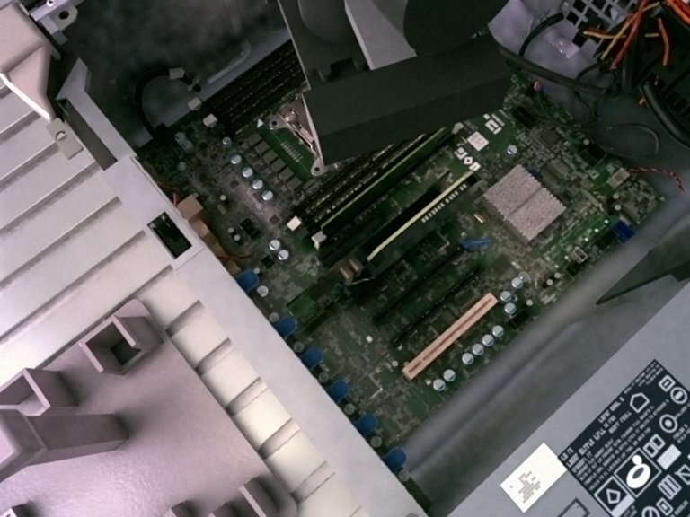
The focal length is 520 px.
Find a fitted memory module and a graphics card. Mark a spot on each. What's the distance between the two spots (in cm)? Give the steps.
Fitted memory module: at (370, 191), depth ~ 38.8 cm
Graphics card: at (409, 221), depth ~ 33.6 cm
Gap in the image plane ~ 3.4 cm
Depth gap = 38.8 - 33.6 = 5.2 cm
Total distance = sqrt(gap in the image plane**2 + depth gap**2) = sqrt(3.4**2 + 5.2**2) = 6.2 cm
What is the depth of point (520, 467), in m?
0.220
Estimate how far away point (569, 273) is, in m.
0.394
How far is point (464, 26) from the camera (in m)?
0.202
